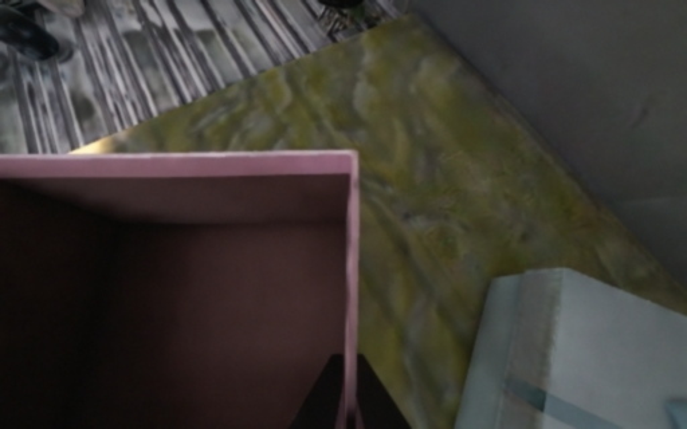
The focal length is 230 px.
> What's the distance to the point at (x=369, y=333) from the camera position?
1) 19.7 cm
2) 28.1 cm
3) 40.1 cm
1) 19.7 cm
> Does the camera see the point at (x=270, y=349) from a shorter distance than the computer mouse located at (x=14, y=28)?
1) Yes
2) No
1) Yes
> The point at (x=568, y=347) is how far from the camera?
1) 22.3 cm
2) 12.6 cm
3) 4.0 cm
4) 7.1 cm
2) 12.6 cm
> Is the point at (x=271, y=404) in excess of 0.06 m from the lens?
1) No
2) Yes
2) Yes
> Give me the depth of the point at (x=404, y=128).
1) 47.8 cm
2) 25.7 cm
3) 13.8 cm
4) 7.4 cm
2) 25.7 cm
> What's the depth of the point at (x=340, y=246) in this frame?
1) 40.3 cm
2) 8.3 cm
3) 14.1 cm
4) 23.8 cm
3) 14.1 cm
